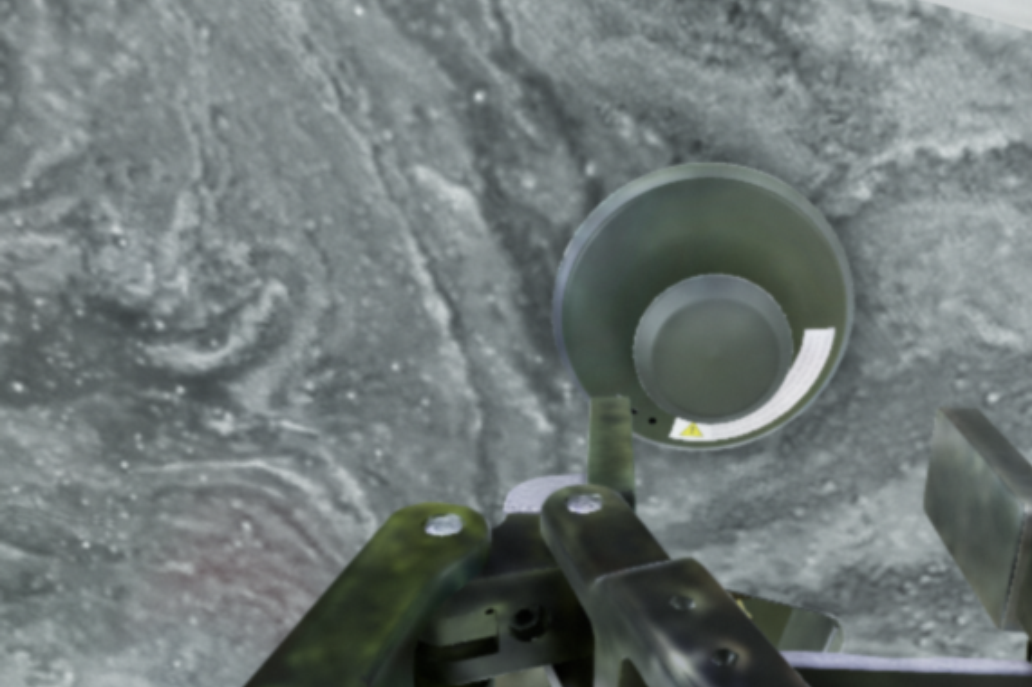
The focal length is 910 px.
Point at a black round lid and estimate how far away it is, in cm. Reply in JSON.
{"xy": [723, 353], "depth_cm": 21.5}
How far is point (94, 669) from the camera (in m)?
0.311
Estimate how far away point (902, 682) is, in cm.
9.3
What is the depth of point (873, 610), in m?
0.291
